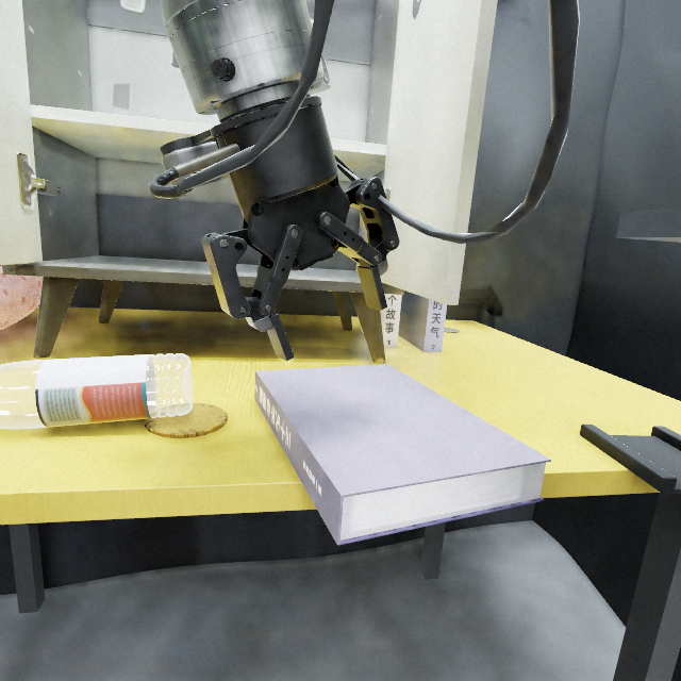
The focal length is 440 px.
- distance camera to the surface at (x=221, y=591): 116.4 cm
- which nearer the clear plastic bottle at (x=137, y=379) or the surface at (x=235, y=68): the surface at (x=235, y=68)
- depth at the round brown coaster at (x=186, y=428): 40.9 cm
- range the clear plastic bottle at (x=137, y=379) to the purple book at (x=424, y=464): 26.4 cm
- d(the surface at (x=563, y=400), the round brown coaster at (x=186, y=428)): 46.9 cm
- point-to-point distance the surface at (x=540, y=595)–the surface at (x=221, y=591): 87.9 cm
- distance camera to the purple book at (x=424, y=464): 30.7 cm
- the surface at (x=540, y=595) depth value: 122.2 cm
